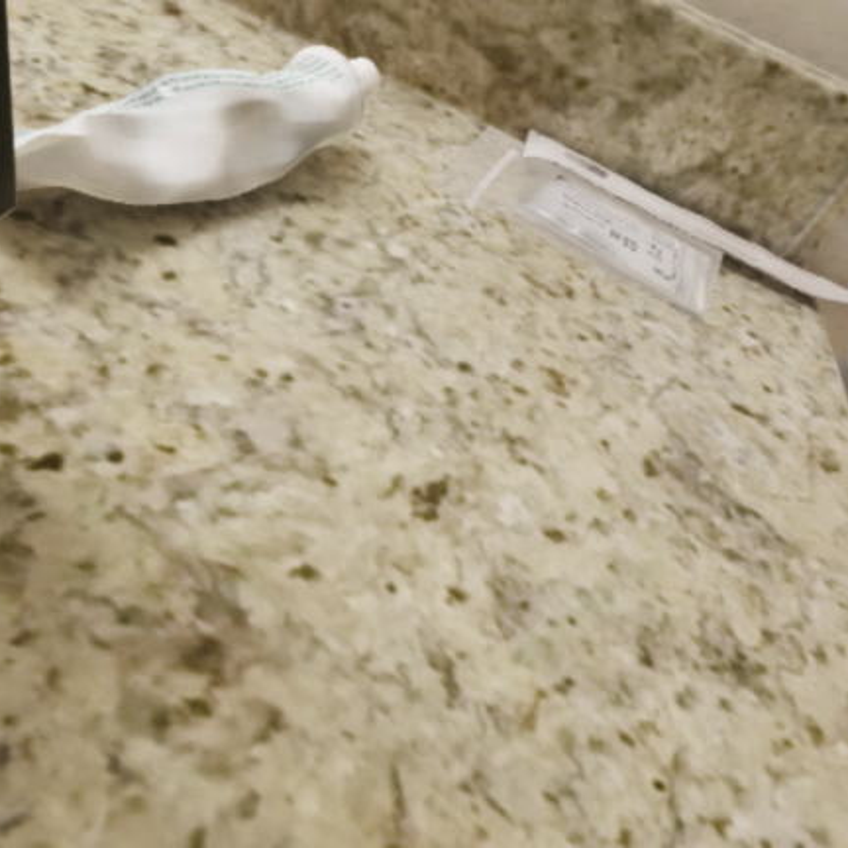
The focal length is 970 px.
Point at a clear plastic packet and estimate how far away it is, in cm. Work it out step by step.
Position in the image: (517, 189)
Endpoints: (459, 155), (712, 293)
Apparent size = sqrt((712 - 459)**2 + (293 - 155)**2) = 288 px
Actual size ~ 11.8 cm
Distance = focal length * actual size / apparent size = 970 * 11.8 / 288 = 39.7 cm
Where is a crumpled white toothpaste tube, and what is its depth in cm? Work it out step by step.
Position in the image: (216, 138)
Endpoints: (178, 72), (201, 200)
Apparent size = sqrt((201 - 178)**2 + (200 - 72)**2) = 130 px
Actual size ~ 3.9 cm
Distance = focal length * actual size / apparent size = 970 * 3.9 / 130 = 29.1 cm
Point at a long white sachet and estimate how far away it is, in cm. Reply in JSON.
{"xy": [540, 144], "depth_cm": 42.7}
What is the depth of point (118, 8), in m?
0.393
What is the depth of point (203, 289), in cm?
27.9
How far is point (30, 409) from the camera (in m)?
0.223
